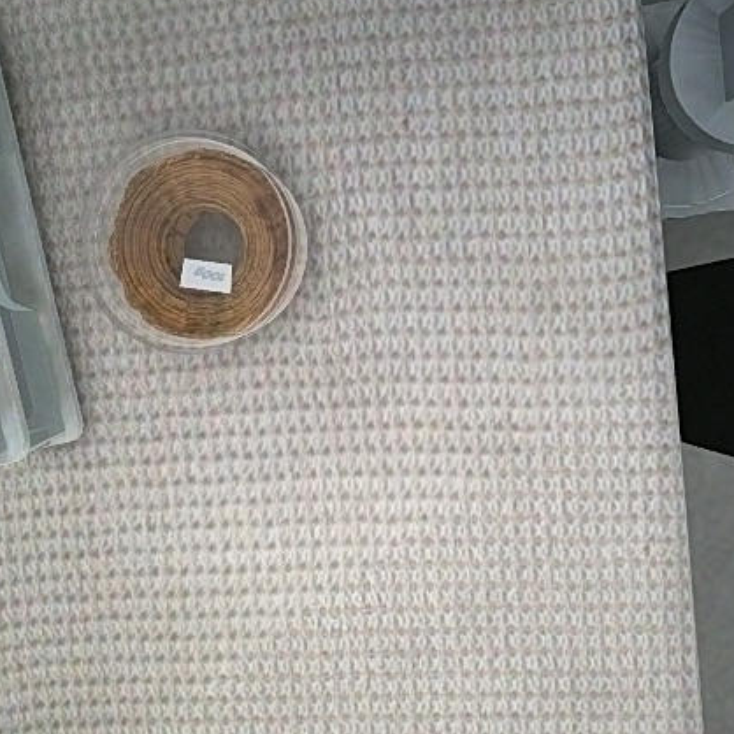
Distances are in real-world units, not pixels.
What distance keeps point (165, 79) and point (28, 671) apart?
31.4 cm

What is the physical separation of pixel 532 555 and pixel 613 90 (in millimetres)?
225

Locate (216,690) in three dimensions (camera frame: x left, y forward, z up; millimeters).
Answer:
(80, 351, -173)

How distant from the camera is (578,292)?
0.352 meters

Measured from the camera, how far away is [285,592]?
351 mm

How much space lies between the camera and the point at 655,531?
14.08 inches

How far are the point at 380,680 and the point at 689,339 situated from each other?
1.225ft

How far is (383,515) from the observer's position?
351 millimetres

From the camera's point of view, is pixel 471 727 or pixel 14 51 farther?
pixel 471 727

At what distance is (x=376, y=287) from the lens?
1.140 ft

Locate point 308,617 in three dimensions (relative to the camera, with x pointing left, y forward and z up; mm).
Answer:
(31, 351, -131)

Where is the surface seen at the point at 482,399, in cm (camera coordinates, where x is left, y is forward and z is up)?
(-5.6, 35.2, -1.7)

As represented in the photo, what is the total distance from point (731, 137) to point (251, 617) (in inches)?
25.23

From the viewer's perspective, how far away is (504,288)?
1.149 ft

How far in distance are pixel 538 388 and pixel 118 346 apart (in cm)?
21.0

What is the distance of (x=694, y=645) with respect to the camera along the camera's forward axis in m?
0.361

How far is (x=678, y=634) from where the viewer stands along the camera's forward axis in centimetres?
36.0

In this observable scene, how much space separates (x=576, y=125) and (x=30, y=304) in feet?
0.902

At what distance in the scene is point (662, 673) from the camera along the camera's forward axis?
36.0 centimetres
